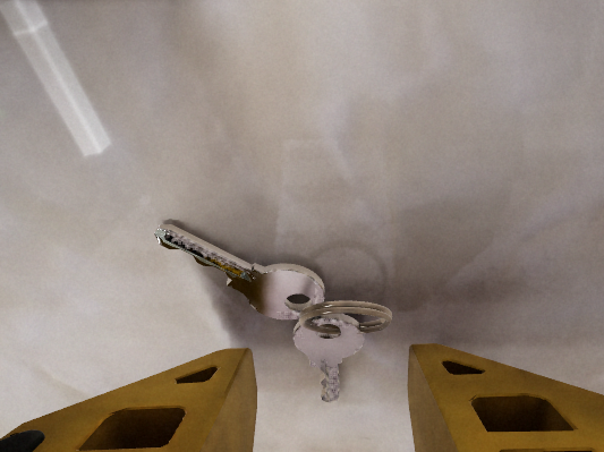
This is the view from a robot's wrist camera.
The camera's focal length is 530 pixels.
What tool-frame translation puts the tip on the point at (448, 317) in centimeters? Return JSON. Use signs: + is left and up and forward. -> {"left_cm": -2.3, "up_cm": 0.7, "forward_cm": 0.6}
Determine the displacement, expressed in the gripper frame, that brings the fingertips to the point at (96, 342). (Unit: centimeters) Return JSON. Count left and up and forward as positive. -> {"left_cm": 4.4, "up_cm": 0.0, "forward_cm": 0.7}
